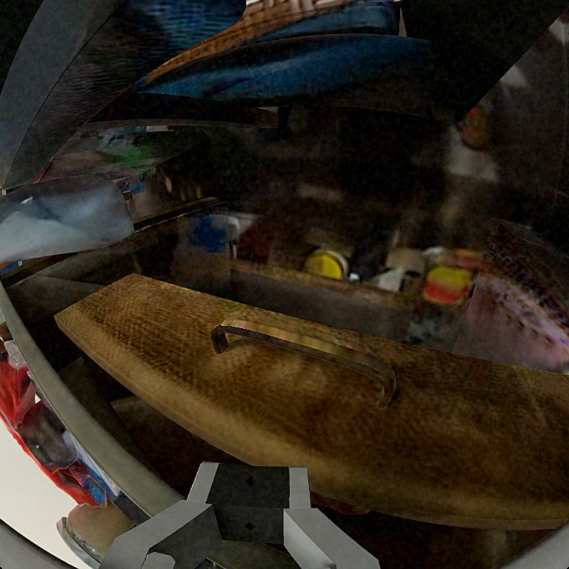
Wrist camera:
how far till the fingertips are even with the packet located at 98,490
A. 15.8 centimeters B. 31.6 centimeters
A. 15.8 centimeters
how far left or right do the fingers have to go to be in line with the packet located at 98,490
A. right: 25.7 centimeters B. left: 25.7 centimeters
B. left: 25.7 centimeters
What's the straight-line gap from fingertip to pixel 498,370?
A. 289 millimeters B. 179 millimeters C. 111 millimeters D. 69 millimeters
B. 179 millimeters
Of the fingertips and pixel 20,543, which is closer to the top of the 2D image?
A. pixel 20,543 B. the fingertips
B. the fingertips
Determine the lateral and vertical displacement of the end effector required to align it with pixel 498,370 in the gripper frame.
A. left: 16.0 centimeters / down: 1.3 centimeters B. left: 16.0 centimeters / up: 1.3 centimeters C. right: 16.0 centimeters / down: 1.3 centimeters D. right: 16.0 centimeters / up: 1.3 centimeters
C. right: 16.0 centimeters / down: 1.3 centimeters
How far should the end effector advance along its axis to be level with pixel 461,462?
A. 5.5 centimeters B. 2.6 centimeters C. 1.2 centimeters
B. 2.6 centimeters
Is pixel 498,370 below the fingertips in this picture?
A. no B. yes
A. no
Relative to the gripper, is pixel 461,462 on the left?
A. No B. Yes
A. No
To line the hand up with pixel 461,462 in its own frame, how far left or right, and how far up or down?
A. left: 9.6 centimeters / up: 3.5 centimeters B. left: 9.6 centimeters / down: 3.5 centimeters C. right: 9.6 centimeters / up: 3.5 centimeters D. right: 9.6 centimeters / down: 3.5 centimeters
D. right: 9.6 centimeters / down: 3.5 centimeters
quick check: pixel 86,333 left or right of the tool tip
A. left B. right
A. left
